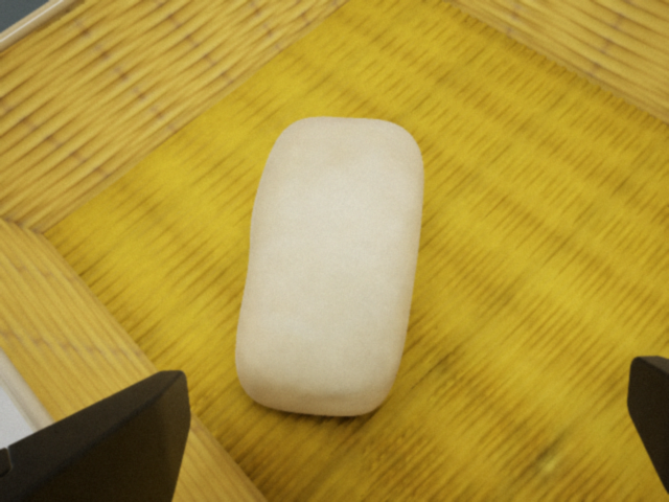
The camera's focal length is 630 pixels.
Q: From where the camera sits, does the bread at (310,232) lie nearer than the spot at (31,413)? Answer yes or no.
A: No
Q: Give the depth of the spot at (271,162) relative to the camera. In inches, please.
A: Around 9.2 inches
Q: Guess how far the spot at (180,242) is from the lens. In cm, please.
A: Around 26.4 centimetres
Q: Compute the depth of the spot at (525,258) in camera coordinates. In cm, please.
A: Around 24.0 centimetres
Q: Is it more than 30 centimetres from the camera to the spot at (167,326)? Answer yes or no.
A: No
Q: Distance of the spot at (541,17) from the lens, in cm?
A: Around 28.4 centimetres
